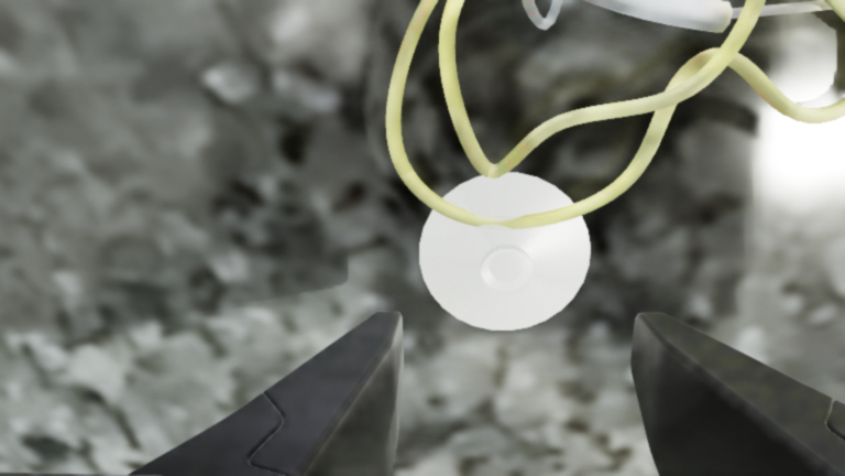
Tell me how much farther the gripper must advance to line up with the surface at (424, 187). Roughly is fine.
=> About 2 centimetres
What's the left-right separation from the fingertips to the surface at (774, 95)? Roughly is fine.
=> 4 centimetres to the right
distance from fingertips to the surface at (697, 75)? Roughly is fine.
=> About 5 centimetres
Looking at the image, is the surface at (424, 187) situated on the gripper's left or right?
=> Left
